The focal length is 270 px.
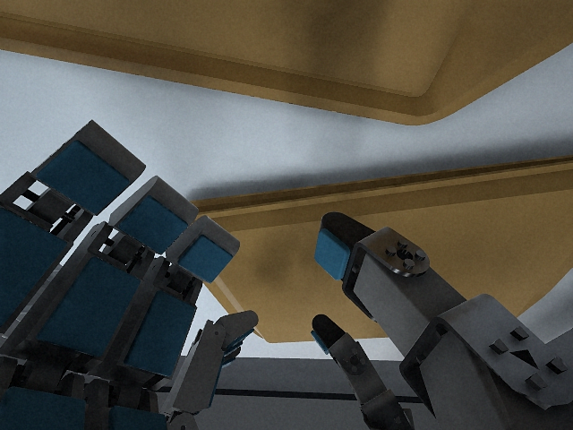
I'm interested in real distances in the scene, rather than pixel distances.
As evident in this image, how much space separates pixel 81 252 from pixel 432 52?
22.3cm

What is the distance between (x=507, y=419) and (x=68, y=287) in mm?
140

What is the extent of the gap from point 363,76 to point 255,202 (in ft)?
0.440

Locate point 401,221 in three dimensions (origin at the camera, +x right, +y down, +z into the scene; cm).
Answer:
(9.8, 0.6, 23.2)

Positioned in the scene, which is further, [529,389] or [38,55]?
[38,55]

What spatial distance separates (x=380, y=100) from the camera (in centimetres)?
19.1

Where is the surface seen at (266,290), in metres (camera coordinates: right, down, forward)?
(-0.024, 0.090, 0.323)

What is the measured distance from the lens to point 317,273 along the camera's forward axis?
0.294 meters

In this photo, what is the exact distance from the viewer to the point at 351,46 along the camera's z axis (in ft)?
0.571

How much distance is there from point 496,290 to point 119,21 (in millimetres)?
424

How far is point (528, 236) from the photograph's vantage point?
0.241 m

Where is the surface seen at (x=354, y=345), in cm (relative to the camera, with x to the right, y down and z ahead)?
(4.9, 9.5, 19.9)

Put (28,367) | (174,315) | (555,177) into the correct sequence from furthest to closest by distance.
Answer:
(555,177), (174,315), (28,367)

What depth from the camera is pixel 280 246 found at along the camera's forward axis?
0.858ft

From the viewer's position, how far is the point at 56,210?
0.342ft

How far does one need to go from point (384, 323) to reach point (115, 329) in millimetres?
109

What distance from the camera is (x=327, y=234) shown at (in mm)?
125

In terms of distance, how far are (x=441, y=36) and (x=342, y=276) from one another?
160 mm

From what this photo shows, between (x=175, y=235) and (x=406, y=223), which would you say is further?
(x=406, y=223)

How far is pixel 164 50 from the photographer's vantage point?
7.02 inches

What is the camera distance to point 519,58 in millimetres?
154

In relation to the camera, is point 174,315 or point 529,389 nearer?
point 529,389

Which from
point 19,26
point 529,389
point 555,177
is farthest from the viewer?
point 555,177
